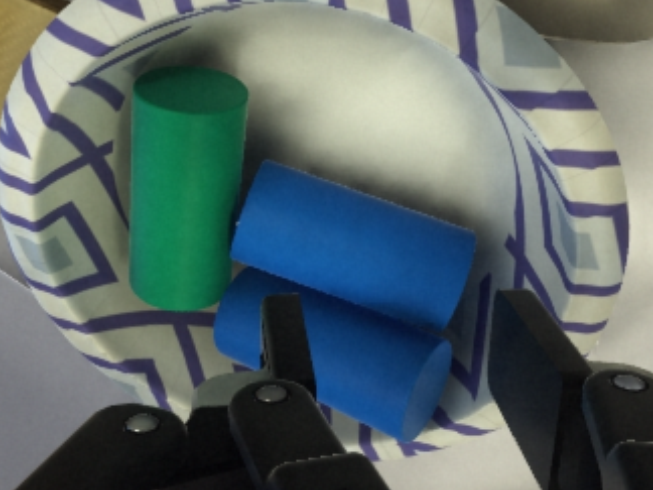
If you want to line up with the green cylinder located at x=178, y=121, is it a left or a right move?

left

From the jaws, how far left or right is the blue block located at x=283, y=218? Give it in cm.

2.0cm left

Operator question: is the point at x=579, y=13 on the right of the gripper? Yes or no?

yes

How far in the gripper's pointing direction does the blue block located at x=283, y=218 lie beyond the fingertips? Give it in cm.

5.3cm

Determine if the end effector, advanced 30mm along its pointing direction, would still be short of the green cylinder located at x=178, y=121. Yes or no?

yes

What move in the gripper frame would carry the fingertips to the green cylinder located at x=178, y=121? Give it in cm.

4.4cm left, 3.3cm up, 4.5cm forward

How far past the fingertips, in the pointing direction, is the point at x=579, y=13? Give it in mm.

44mm

